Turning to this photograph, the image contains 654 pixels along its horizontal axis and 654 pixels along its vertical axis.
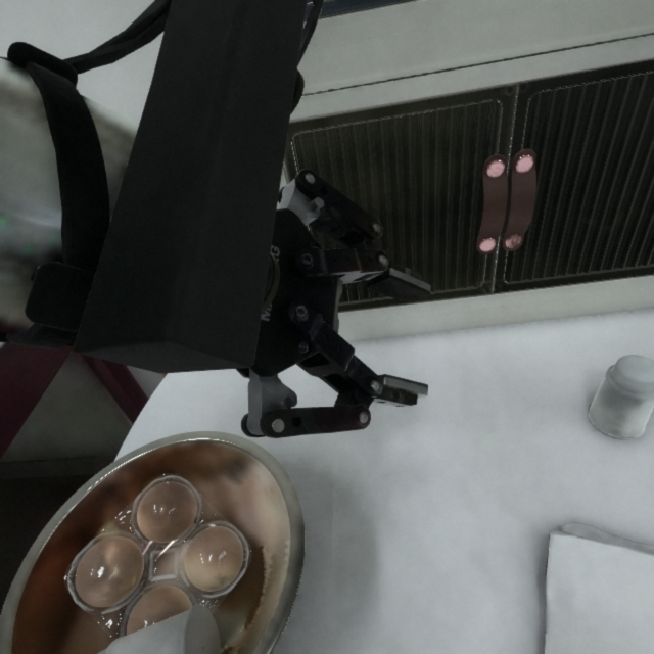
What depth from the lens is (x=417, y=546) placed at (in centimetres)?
31.5

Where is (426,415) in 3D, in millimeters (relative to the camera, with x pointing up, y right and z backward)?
(-86, 97, -403)

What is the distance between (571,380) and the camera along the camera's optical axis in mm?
407

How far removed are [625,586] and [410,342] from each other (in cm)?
28.3

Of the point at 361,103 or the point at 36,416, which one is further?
the point at 36,416

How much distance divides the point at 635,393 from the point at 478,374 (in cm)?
13.6

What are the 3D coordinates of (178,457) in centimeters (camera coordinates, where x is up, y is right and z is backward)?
(-10.7, -12.2, -34.0)

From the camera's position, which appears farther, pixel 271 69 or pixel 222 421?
pixel 222 421

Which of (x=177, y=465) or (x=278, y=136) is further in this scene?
(x=177, y=465)

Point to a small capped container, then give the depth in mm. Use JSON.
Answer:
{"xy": [618, 401], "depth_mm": 333}

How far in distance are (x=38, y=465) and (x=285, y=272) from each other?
1.474 m

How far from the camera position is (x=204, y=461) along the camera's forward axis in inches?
13.41

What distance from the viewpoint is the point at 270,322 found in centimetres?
18.7

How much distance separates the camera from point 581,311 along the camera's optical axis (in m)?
0.465

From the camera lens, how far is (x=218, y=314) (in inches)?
3.15

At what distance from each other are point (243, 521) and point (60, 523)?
0.431 feet

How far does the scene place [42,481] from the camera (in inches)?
52.44

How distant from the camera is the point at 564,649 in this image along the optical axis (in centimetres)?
24.0

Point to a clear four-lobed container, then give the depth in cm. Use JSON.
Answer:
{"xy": [144, 581], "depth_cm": 28.6}
